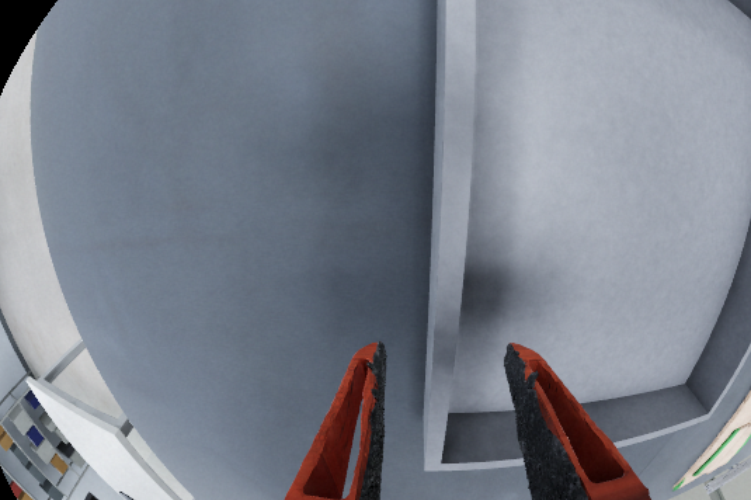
How far is the point at column 562, row 195 from the end effector fingertips?
1) 31 mm
2) 50 mm
3) 82 mm
Answer: 3) 82 mm
How far is the point at column 135, row 424 from the end effector fingertips?
1) 352 mm
2) 647 mm
Answer: 1) 352 mm
How far is the point at column 139, row 294 from the end effector fingertips?
1) 189 mm
2) 397 mm
Answer: 1) 189 mm
